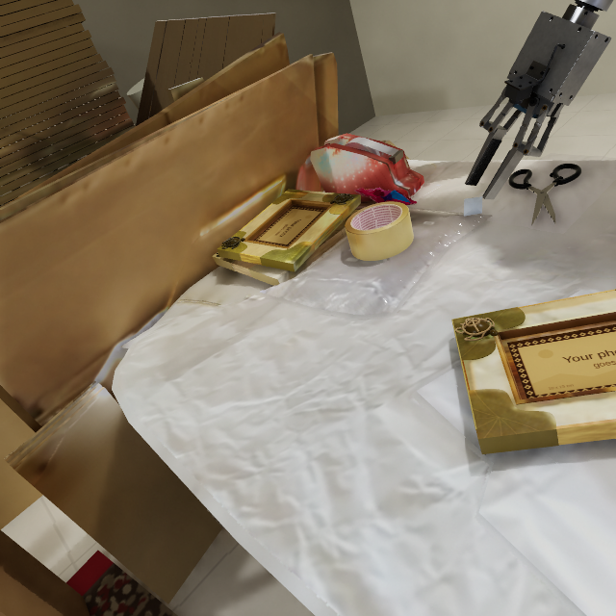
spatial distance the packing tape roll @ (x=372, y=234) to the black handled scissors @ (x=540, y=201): 0.259 meters.
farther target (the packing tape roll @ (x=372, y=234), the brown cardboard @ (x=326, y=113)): The brown cardboard.
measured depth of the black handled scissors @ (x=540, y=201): 0.690 meters.
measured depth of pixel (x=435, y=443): 0.425 meters.
